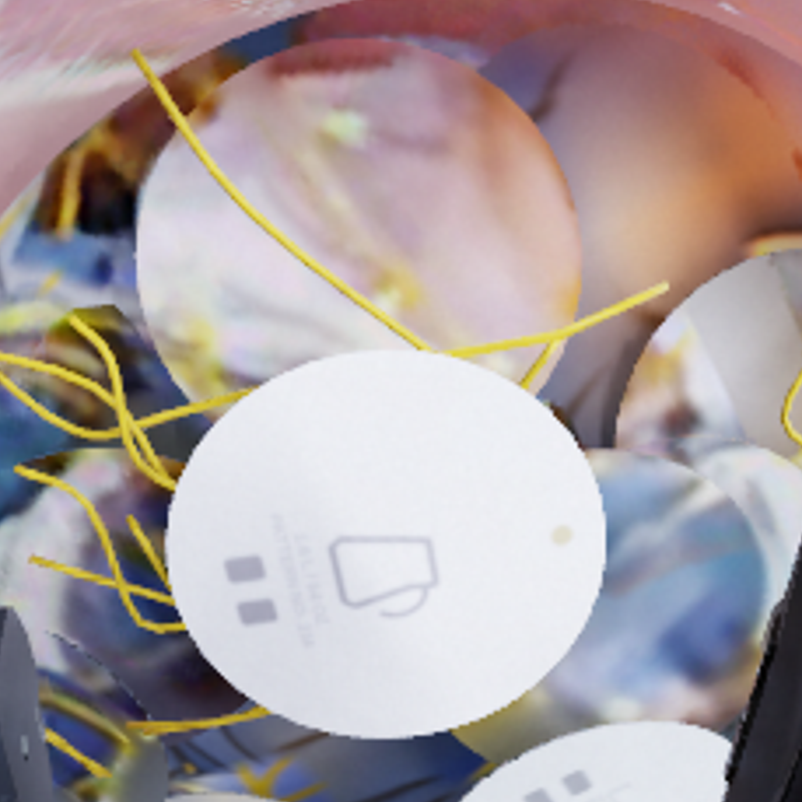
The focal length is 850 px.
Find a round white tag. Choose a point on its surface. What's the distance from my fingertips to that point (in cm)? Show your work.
Where the fingertips would meet: pixel (377, 670), depth ≈ 7.1 cm
Round white tag: pixel (341, 502), depth ≈ 9.5 cm
Forward = object depth − fingertip depth = 9.5 − 7.1 = 2.4 cm
Right of the fingertips ≈ -0.4 cm
Down from the fingertips ≈ -1.2 cm
Straight-line distance = √(forward² + right² + down²) = √(2.4² + (-0.4)² + (-1.2)²) = 2.7 cm
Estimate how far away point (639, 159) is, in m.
0.098
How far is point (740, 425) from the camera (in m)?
0.106
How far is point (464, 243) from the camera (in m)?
0.094
